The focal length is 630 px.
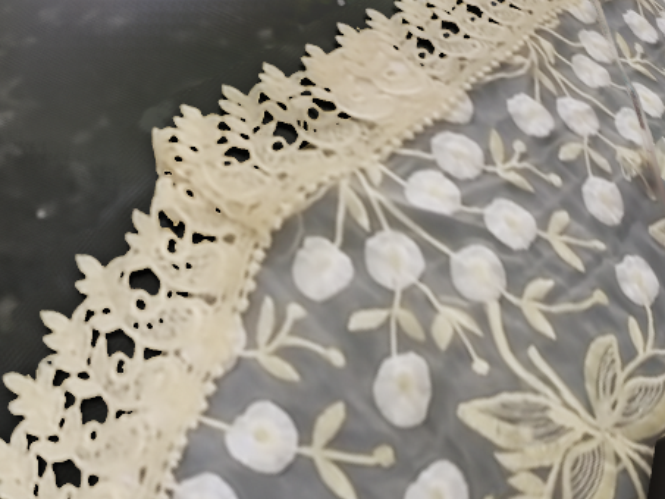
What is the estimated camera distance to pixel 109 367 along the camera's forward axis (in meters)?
0.225

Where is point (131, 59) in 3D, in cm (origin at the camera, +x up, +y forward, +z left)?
(10.3, 30.8, 10.1)

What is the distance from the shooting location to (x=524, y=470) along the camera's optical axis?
0.757 ft

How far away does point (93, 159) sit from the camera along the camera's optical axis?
0.274 meters

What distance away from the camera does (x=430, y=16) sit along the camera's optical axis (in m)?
0.355

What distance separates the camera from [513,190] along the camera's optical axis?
29.5 centimetres

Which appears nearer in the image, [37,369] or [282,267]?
[37,369]

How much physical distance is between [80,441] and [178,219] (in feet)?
0.334

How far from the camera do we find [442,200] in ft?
0.936

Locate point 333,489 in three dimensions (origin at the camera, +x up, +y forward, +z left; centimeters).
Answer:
(-8.7, 21.6, -0.2)

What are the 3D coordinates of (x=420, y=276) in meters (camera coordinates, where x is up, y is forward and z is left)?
(-0.011, 0.264, -0.037)

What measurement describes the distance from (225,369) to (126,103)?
5.76 inches

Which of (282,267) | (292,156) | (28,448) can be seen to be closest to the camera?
(28,448)

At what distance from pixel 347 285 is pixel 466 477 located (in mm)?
90

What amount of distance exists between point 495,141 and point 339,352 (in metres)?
0.141

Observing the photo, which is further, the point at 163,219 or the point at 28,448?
the point at 163,219

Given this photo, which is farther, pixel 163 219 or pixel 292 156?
pixel 292 156

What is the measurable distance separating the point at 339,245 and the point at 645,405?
0.155m

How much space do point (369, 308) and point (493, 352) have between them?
0.182ft

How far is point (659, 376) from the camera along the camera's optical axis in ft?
0.856

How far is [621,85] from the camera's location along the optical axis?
351 millimetres

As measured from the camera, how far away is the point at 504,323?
0.260m

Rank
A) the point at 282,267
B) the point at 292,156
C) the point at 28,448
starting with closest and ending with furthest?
1. the point at 28,448
2. the point at 282,267
3. the point at 292,156
